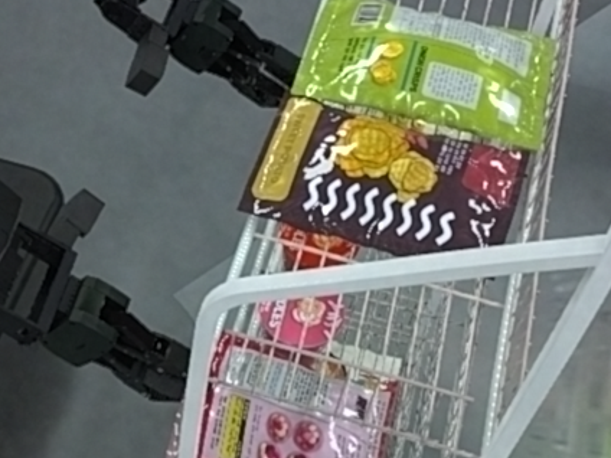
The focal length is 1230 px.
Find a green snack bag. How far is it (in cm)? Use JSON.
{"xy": [382, 48], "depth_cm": 120.7}
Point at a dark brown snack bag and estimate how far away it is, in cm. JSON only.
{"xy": [310, 147], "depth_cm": 115.4}
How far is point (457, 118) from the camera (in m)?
1.175
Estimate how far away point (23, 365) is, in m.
1.887
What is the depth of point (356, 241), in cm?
111.7
